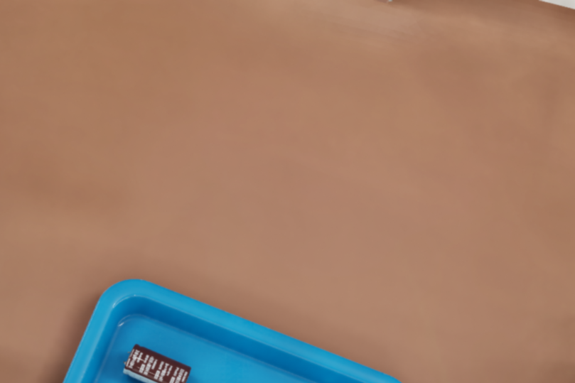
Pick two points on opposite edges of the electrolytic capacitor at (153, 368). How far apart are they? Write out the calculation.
Physical size ≈ 6.1 cm
Edges: (128, 358), (186, 382)
Size in the image = sqrt((186 - 128)^2 + (382 - 358)^2) = 63 px
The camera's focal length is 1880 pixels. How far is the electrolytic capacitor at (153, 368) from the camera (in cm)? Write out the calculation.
Distance = focal length * physical size / size in the image = 1880 * 6.1 / 63 = 182.0 cm
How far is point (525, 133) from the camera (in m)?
2.037
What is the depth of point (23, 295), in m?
1.896
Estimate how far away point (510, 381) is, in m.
1.922
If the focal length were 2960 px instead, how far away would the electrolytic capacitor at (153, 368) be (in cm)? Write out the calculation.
Distance = focal length * physical size / size in the image = 2960 * 6.1 / 63 = 286.6 cm
